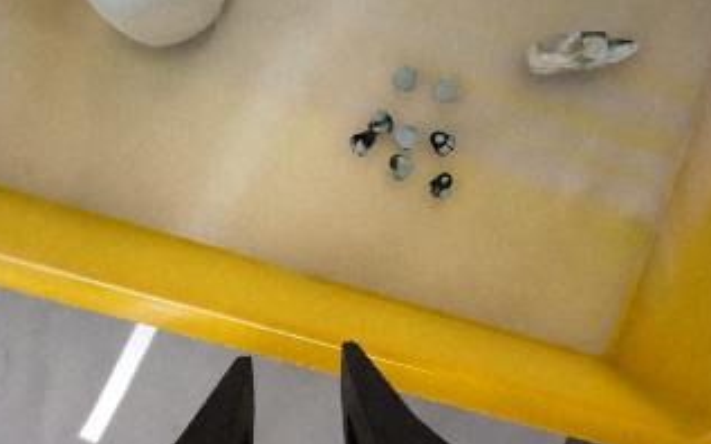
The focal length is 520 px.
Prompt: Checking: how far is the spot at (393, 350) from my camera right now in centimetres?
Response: 19.6

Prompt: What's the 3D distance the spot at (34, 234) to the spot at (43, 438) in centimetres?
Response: 11.2

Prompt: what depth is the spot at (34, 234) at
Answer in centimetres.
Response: 19.1

